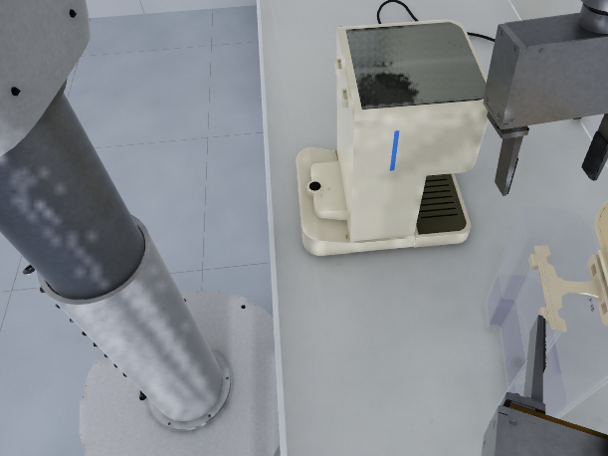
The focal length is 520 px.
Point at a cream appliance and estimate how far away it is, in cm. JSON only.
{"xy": [420, 90], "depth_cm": 61.1}
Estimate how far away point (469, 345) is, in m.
0.711
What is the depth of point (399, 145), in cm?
62.6
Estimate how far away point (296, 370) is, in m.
0.694
